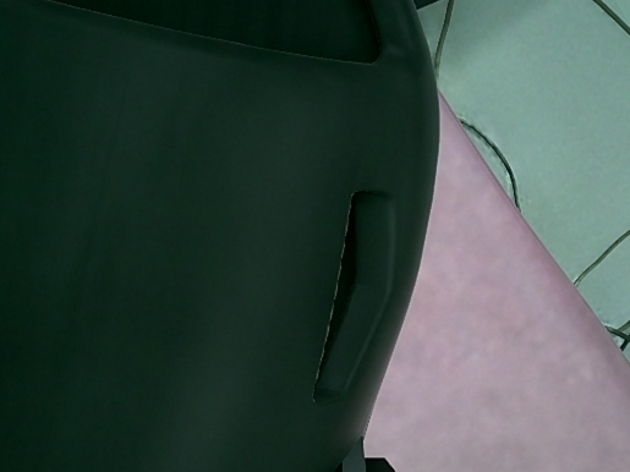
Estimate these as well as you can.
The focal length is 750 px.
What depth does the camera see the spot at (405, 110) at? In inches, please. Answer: 6.1 inches
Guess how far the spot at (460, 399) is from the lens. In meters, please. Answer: 0.329 meters
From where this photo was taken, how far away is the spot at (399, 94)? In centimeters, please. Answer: 15.4 centimeters
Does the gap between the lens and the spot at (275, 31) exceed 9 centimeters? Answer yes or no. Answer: yes
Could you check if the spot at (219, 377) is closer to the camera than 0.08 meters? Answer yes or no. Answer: no
